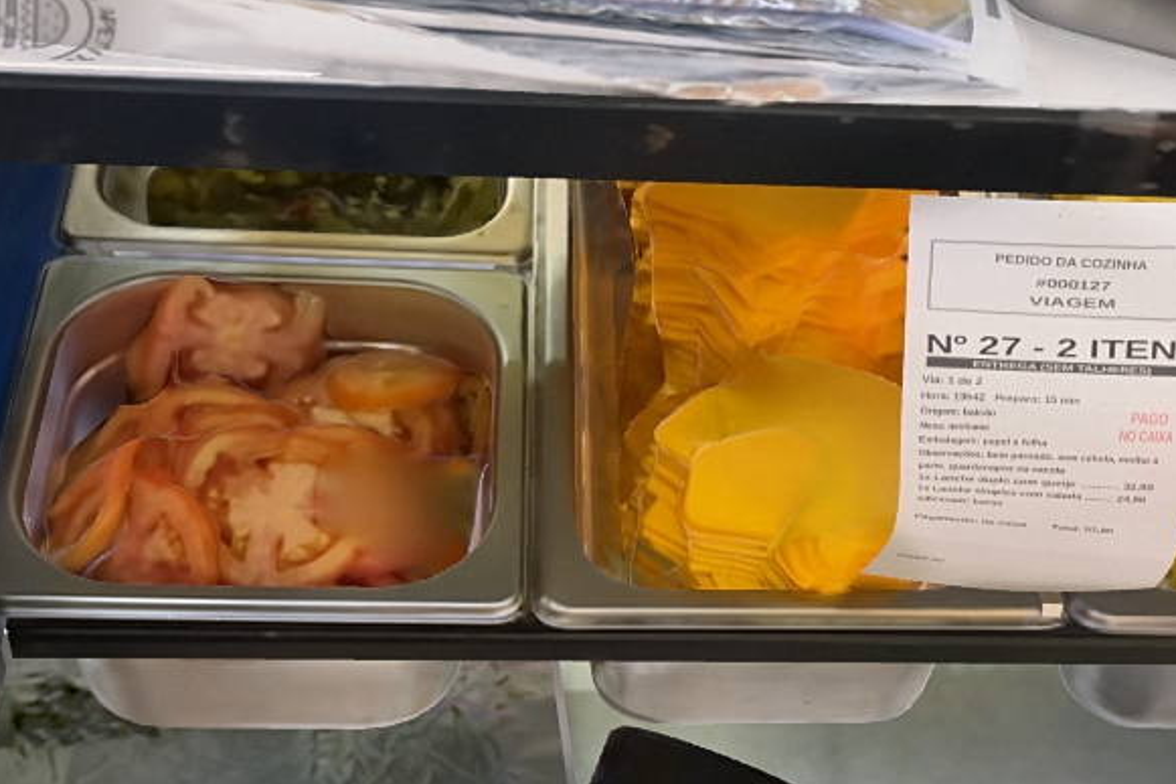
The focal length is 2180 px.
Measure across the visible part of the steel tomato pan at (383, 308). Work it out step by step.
True size: about 18.3 cm
Edges: (2, 435), (527, 442)
Size in pixels = sqrt((527 - 2)^2 + (442 - 435)^2) = 525 px
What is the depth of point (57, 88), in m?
0.521
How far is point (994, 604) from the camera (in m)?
0.759
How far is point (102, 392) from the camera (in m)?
0.839
